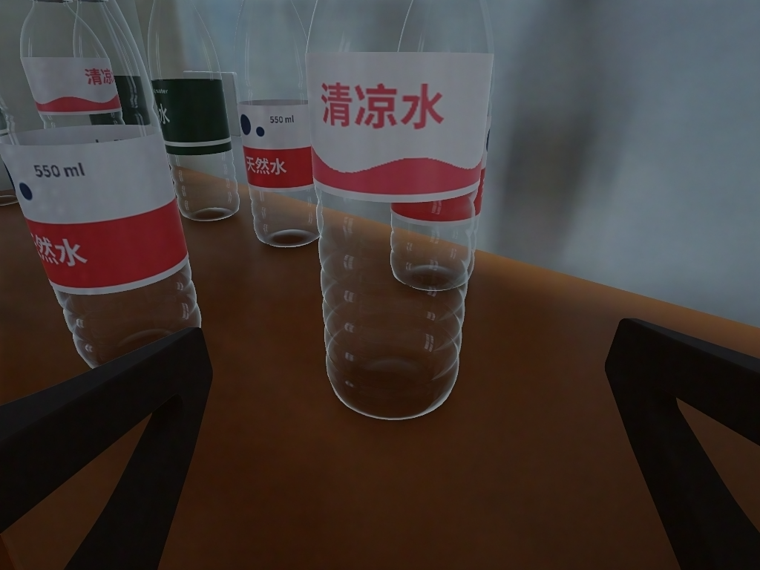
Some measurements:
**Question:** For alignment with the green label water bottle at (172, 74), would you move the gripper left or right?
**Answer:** left

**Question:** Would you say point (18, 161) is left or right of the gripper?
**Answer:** left

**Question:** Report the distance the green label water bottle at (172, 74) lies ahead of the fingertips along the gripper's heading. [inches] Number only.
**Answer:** 13.6

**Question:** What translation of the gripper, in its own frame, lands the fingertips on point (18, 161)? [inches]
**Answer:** left: 5.9 / up: 0.6 / forward: 3.9

